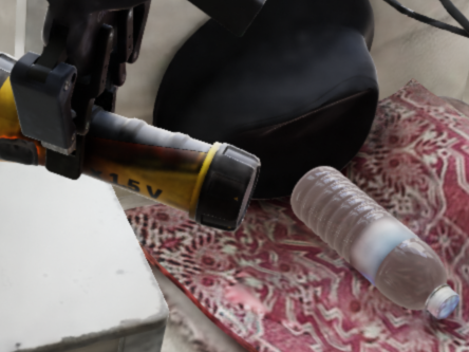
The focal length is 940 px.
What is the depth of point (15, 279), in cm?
61.8
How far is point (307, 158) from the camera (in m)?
0.958
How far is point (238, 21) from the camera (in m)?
0.432
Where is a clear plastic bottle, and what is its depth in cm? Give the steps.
Pixel: (399, 277)
Edges: (346, 261), (389, 212)
Apparent span = sqrt((389 - 346)**2 + (261 - 212)**2) = 65 px
True span ~ 6.1 cm
Distance from the camera = focal length * true span / apparent span = 940 * 6.1 / 65 = 88.2 cm
